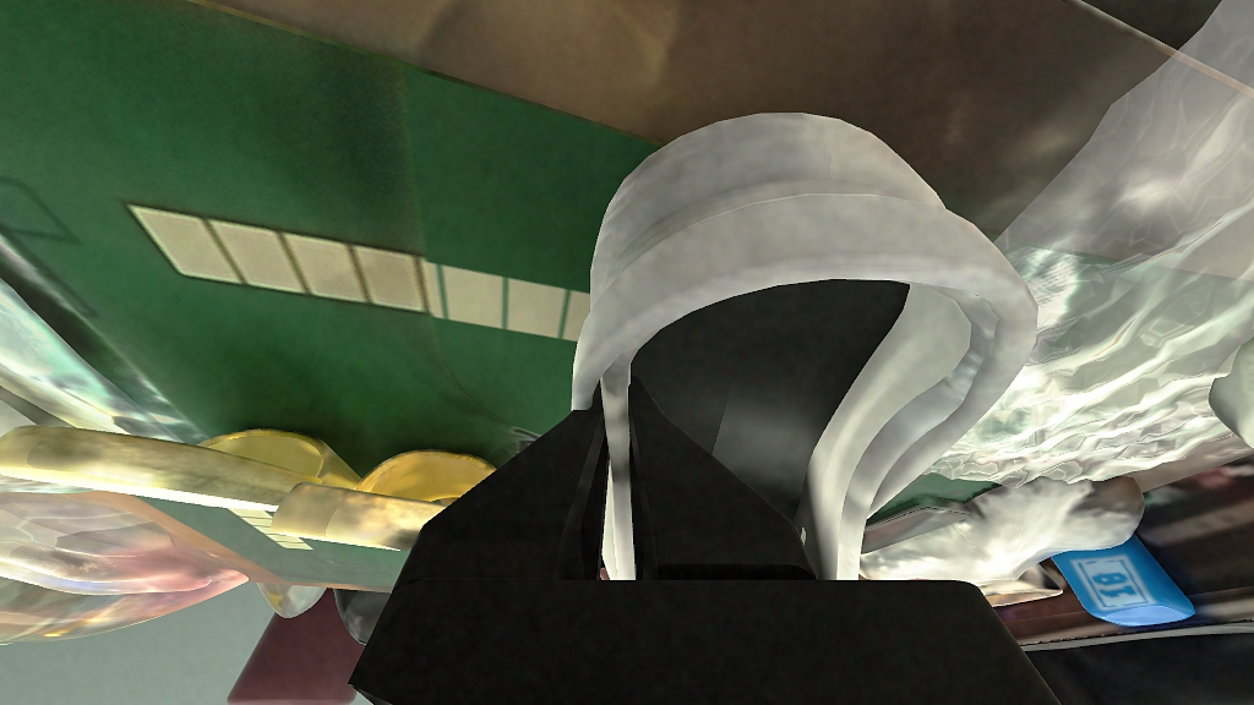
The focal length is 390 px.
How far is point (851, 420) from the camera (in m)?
0.120
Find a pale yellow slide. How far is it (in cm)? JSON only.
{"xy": [281, 457], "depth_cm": 33.5}
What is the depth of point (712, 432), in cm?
15.5
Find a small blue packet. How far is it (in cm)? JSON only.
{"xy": [1133, 585], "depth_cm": 39.1}
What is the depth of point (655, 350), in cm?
12.2
